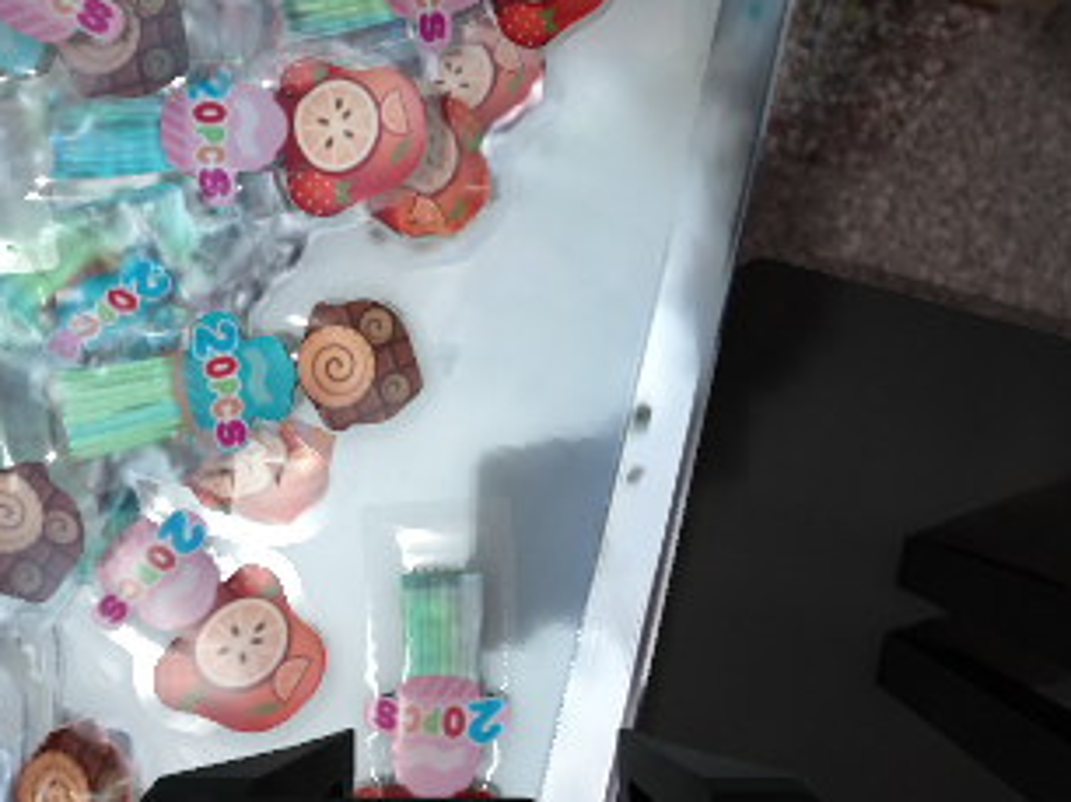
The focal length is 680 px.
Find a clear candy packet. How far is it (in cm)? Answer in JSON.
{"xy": [446, 726], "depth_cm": 25.4}
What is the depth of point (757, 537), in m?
0.661
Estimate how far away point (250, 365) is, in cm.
25.8
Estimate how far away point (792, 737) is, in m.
0.648
